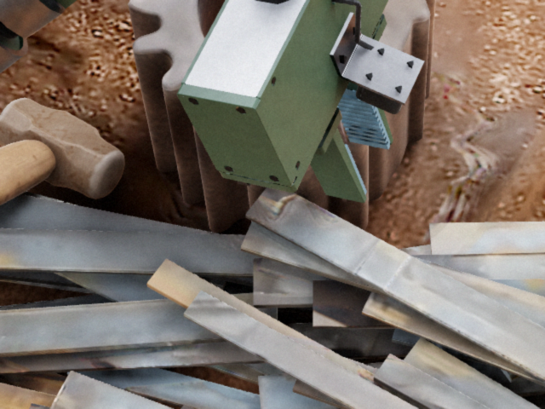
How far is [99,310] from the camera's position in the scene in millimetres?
1082

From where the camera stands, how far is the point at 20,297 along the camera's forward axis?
1.123 meters

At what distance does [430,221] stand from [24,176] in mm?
273

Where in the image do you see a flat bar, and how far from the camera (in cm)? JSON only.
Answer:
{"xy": [325, 238], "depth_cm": 104.4}

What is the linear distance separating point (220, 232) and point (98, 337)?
0.123 metres

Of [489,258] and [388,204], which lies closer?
[489,258]

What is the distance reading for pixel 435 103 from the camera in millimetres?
1187

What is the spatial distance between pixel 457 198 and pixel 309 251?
148 mm

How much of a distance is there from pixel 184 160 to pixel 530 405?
0.910ft

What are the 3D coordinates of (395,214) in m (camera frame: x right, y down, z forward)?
(0.083, 0.007, 1.138)

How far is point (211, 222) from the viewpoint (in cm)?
112.9

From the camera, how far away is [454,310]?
3.337 feet

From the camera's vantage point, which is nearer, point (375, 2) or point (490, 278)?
point (375, 2)

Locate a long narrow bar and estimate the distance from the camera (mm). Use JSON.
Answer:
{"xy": [219, 317], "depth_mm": 1038}

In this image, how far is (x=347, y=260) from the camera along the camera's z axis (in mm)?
1035

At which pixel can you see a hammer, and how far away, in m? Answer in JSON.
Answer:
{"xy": [98, 163], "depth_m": 1.124}

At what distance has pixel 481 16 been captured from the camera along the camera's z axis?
1224 millimetres

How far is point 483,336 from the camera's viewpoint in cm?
100.8

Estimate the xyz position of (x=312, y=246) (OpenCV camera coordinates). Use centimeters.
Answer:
(2.5, 2.6, 104.0)

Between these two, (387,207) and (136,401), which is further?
(387,207)
